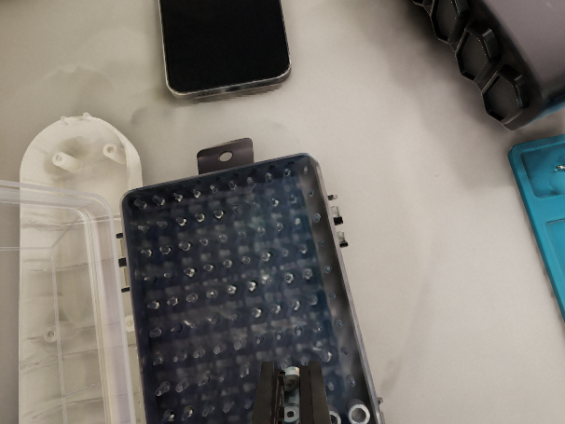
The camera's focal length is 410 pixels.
Q1. Please tell me the depth of the black smartphone at pixel 199,34 as seen from the camera. (Unit: metres) Round it. Reply in plain English.
A1. 0.23m or so.

Q2. Could you check if the spot at pixel 225,369 is closer to the camera than 0.4m?
A2. Yes.

Q3. Please tell me the depth of the spot at pixel 99,116 as seen from the camera. (Unit: metres) Round it. Reply in plain English.
A3. Roughly 0.24m from the viewpoint.

Q4. Depth estimate for the spot at pixel 530,25, please. (Unit: metres) Round it. Reply in plain English.
A4. It's 0.17m away.

Q5. Along the viewing direction, how far away is the spot at pixel 445,299? (Unit: metres) Round it. Reply in plain English.
A5. Around 0.21m.

